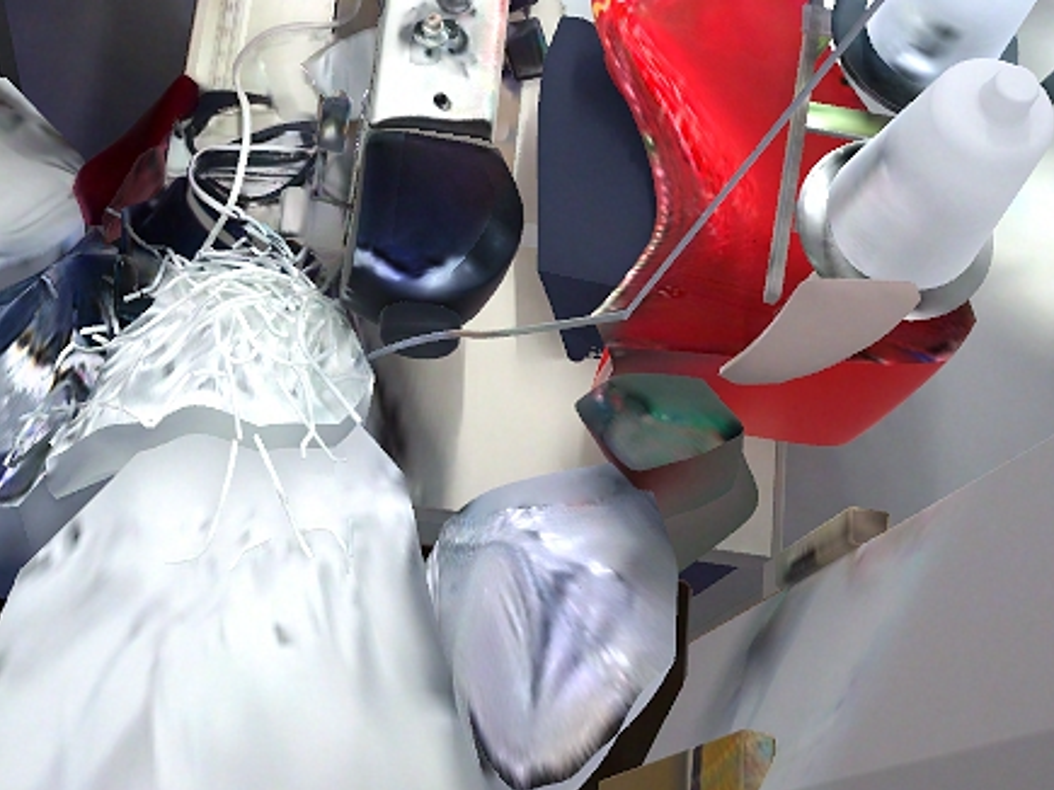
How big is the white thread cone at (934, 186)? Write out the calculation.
Physical size ≈ 16.6 cm
Edges: (855, 266), (1039, 82)
Size in pixels = sqrt((1039 - 855)^2 + (266 - 82)^2) = 260 px
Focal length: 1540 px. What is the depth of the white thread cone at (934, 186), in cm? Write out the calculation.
Depth = focal length * physical size / size in pixels = 1540 * 16.6 / 260 = 98.3 cm
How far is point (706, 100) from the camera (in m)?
1.199
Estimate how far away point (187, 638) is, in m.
1.121
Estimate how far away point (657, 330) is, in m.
1.133
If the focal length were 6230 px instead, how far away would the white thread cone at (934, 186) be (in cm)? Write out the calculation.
Depth = focal length * physical size / size in pixels = 6230 * 16.6 / 260 = 397.8 cm
